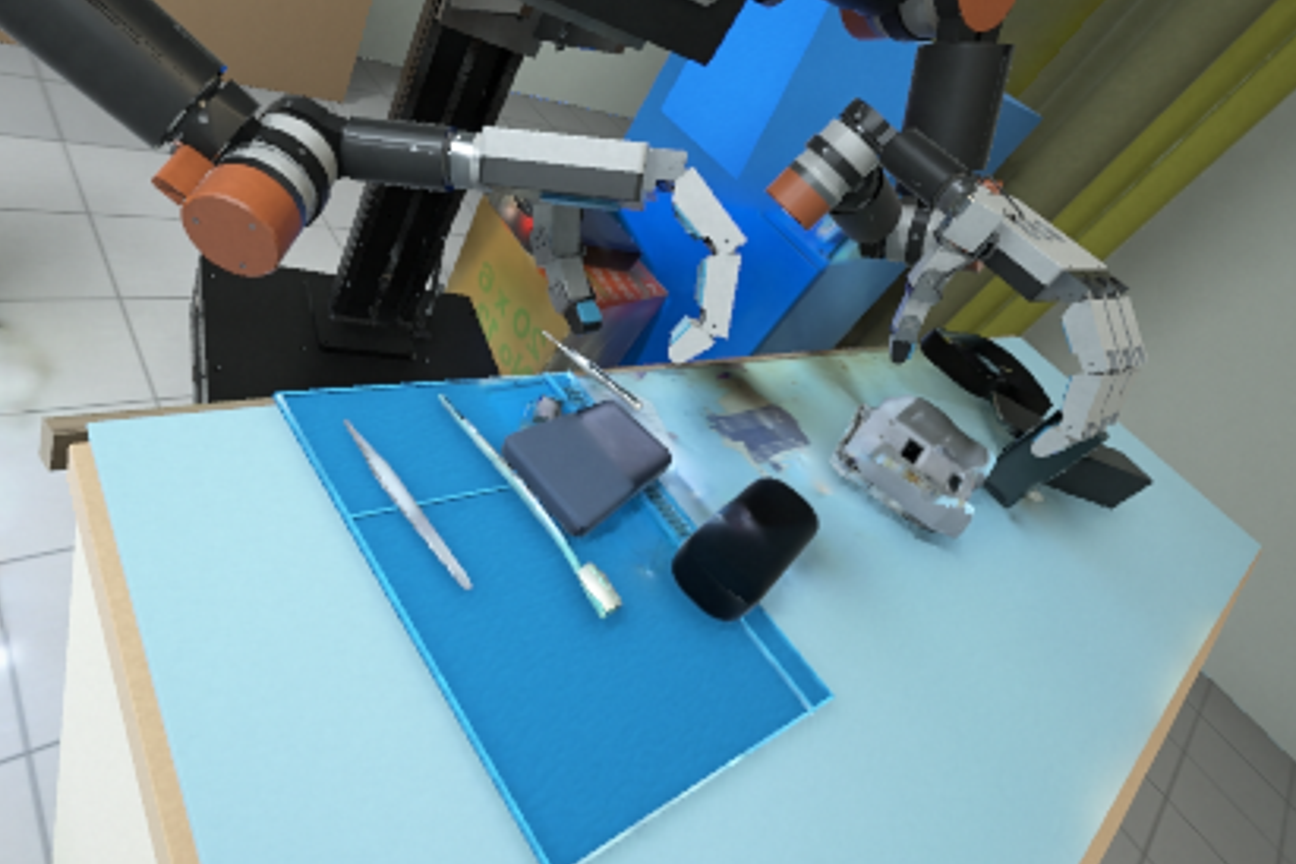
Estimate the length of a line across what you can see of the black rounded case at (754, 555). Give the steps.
Actual size ≈ 5.9 cm
Opposite edges: (712, 513), (778, 579)
Size in pixels = √((778 - 712)² + (579 - 513)²) = 93 px
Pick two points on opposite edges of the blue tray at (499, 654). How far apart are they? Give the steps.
Actual size ≈ 30.4 cm
Opposite edges: (425, 381), (693, 791)
Size in pixels = √((693 - 425)² + (791 - 381)²) = 490 px
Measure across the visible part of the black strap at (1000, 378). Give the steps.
Actual size ≈ 20.0 cm
Opposite edges: (926, 334), (1049, 408)
Size in pixels = √((1049 - 926)² + (408 - 334)²) = 144 px
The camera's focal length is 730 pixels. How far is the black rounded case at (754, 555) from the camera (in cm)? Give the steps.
Depth = focal length · actual size / size in pixels = 730 · 5.9 / 93 = 46.3 cm
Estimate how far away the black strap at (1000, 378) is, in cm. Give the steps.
Depth = focal length · actual size / size in pixels = 730 · 20.0 / 144 = 101.4 cm
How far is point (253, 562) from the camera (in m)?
0.367
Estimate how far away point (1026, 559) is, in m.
0.739
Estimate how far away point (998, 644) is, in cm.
61.1
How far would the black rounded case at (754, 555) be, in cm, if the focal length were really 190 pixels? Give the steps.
Depth = focal length · actual size / size in pixels = 190 · 5.9 / 93 = 12.1 cm
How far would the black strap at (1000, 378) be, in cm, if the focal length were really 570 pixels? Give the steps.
Depth = focal length · actual size / size in pixels = 570 · 20.0 / 144 = 79.2 cm
